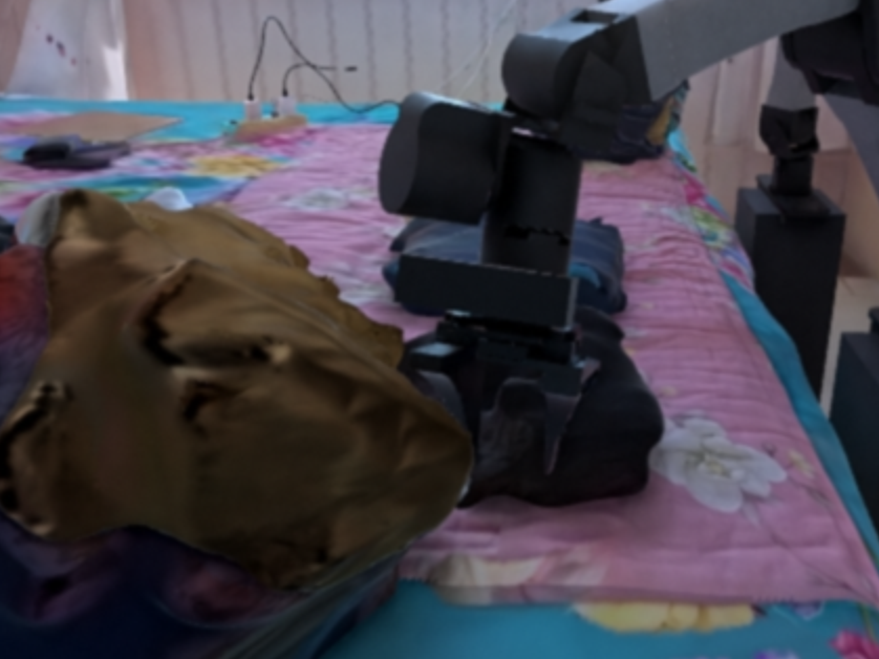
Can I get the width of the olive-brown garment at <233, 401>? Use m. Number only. 0.22
